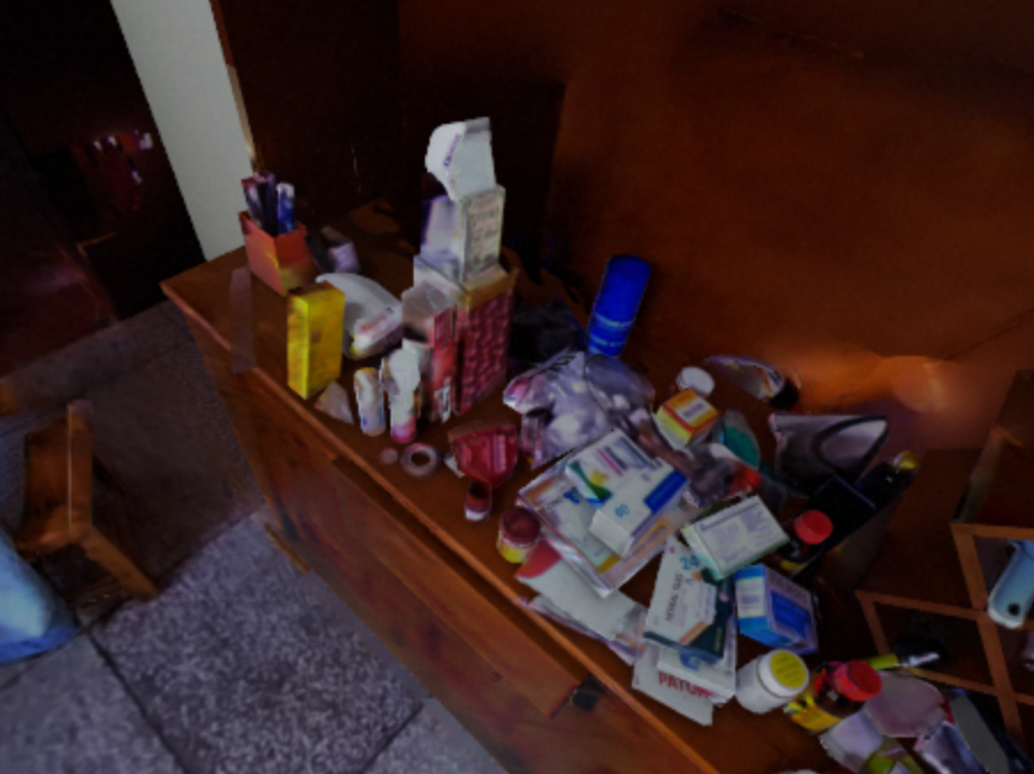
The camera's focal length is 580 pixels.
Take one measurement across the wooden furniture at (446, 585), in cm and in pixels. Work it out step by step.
True size ≈ 37.7 cm
Edge pixels: (335, 487), (571, 695)
Apparent size = √((571 − 335)² + (695 − 487)²) = 315 px
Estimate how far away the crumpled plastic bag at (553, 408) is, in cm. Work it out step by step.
True size ≈ 10.4 cm
Edge pixels: (536, 367), (571, 450)
Apparent size = √((571 − 536)² + (450 − 367)²) = 90 px
Distance = focal length × true size ÷ apparent size = 580 × 10.4 ÷ 90 = 67.0 cm
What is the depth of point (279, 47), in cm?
73.7
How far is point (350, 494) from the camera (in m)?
0.724
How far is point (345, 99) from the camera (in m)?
0.853
